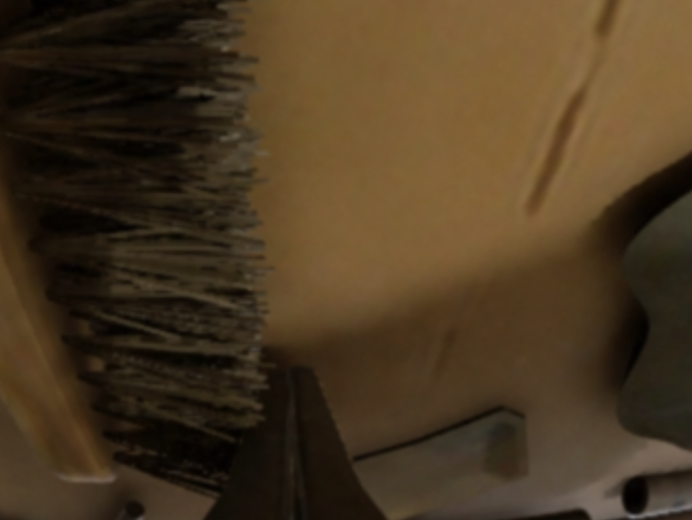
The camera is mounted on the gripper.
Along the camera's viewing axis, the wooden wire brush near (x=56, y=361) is 70 millimetres out.
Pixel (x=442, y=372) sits 117 millimetres from the camera.
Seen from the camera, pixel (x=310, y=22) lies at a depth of 68 millimetres.
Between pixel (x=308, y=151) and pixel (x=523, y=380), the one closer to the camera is pixel (x=308, y=151).
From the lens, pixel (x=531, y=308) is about 107 millimetres away.
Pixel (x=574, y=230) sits 96 millimetres from the camera.
